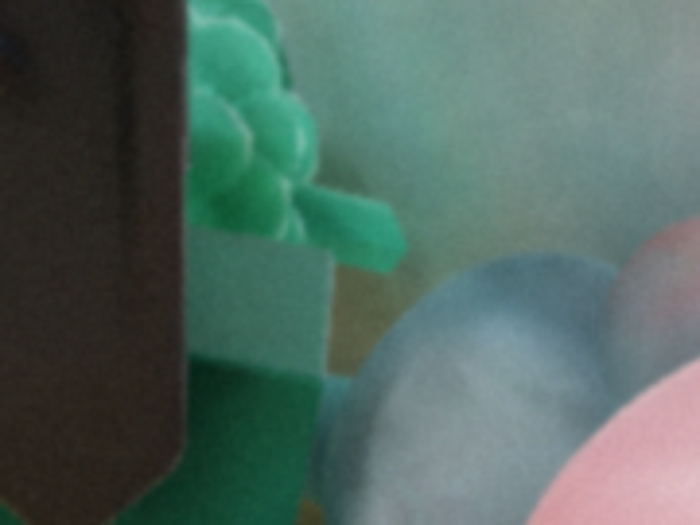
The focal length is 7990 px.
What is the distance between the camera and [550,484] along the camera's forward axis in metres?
0.591

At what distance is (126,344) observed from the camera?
570 millimetres

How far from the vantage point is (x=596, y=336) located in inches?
23.63

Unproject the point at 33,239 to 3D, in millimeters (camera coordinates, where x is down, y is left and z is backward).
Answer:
(-2, 22, -566)

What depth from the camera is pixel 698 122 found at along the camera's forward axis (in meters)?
0.615

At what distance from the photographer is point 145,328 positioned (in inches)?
22.41

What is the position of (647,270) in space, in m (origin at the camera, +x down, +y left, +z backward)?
(0.001, -0.022, -0.599)

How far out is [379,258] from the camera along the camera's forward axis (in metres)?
0.649

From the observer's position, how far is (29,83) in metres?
0.560

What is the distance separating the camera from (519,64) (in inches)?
24.94

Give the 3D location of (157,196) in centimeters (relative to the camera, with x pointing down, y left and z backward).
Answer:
(-0.5, 1.4, -56.4)

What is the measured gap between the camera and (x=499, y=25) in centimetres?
63.5
